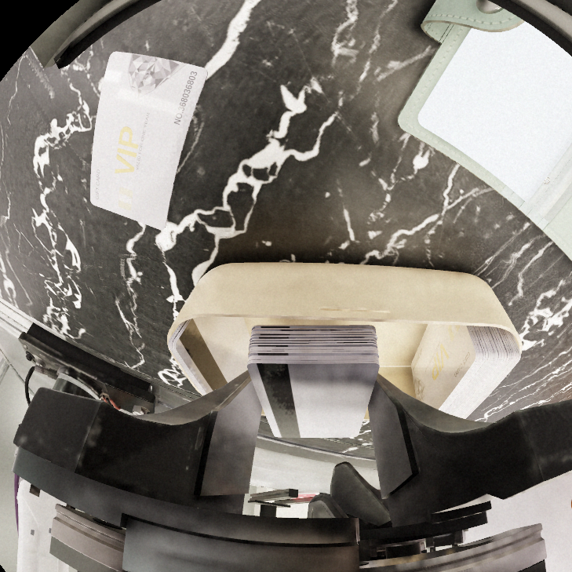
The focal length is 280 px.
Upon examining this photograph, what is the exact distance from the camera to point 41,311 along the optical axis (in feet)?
0.731

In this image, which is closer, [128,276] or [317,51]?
[317,51]

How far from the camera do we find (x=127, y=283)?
177 millimetres

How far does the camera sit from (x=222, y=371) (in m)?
0.158

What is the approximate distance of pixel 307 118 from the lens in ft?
0.329

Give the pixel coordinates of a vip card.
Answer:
(139, 118)

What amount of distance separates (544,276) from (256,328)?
17.1 centimetres

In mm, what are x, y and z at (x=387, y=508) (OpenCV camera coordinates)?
(69, 163, 151)

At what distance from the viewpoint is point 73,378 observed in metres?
0.243

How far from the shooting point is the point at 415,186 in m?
0.110

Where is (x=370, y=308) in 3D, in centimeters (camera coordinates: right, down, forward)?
(3.3, 0.9, 10.8)

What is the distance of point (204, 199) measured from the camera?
131 millimetres

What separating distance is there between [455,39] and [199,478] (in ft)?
0.549

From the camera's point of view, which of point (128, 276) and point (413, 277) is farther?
point (128, 276)

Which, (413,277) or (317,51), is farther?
(413,277)

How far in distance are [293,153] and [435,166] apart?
6.0 centimetres

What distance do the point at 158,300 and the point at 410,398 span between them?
0.551ft

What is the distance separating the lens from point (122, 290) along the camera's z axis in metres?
0.182
